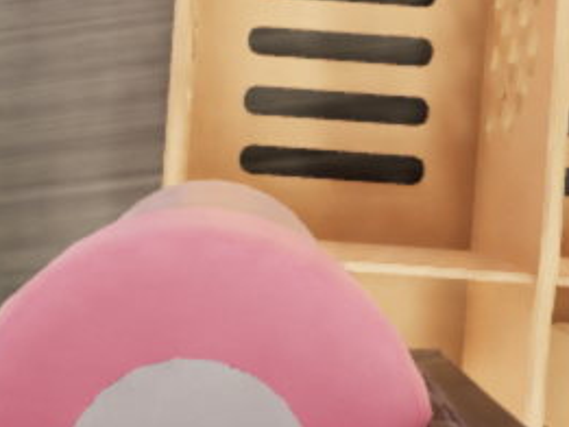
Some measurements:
<question>Please give distance of the spot at [97, 310] from the spot at [103, 380]. I need it in mm.</question>
<answer>Around 6 mm.</answer>
<question>Which has the larger distance to the camera, the spot at [461, 22] or the spot at [97, 310]?</question>
<answer>The spot at [461, 22].</answer>
<question>Which of the two, the spot at [554, 59] or the spot at [448, 181], is further from the camera?</question>
<answer>The spot at [448, 181].</answer>
<question>Which is further into the scene, the spot at [543, 262] or the spot at [103, 380]?</question>
<answer>The spot at [543, 262].</answer>
